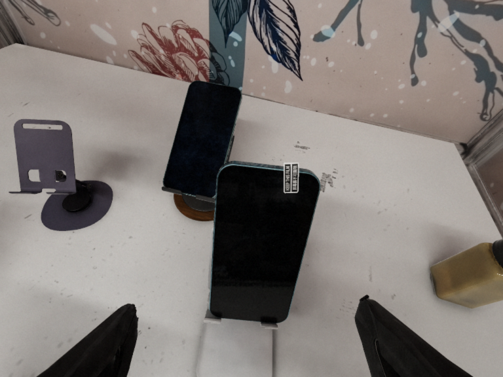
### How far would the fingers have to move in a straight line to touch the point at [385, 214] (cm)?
34.3 cm

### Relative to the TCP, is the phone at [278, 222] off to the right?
Yes

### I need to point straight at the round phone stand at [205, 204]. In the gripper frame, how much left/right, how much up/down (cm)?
Left: 5.9 cm, down: 7.3 cm

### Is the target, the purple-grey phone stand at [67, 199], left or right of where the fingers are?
Left

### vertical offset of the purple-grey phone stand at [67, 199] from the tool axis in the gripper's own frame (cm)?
Down: 5.9 cm

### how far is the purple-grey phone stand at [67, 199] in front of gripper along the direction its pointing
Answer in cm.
21.7 cm

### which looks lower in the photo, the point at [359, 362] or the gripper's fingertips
The point at [359, 362]

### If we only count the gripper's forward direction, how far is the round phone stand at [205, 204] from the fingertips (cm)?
22.5 cm

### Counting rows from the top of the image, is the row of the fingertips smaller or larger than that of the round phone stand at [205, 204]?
Larger

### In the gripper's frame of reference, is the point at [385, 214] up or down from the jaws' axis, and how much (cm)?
Down: 10.4 cm

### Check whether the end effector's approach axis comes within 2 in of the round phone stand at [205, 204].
No

